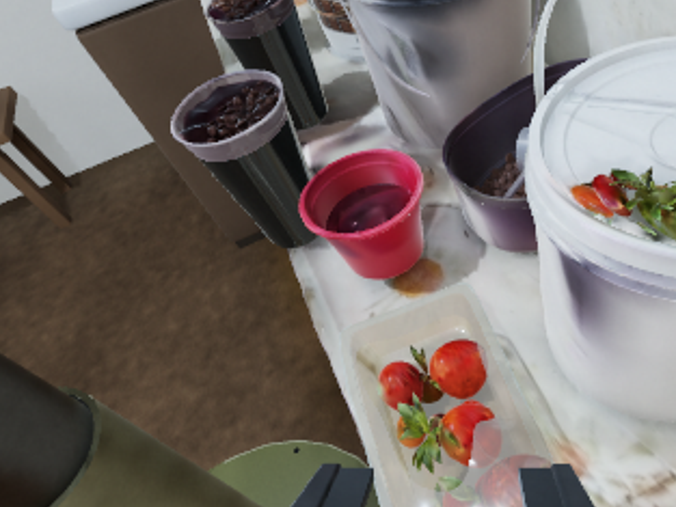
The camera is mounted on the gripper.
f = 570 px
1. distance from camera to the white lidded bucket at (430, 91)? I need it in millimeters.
545 millimeters
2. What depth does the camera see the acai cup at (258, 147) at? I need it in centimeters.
47.2 centimeters
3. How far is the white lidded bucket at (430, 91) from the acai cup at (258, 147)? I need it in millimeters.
180 millimeters
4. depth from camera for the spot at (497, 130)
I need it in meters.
0.522 meters
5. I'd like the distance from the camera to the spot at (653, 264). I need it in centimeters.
22.4 centimeters
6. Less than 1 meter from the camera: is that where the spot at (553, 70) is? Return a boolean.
true
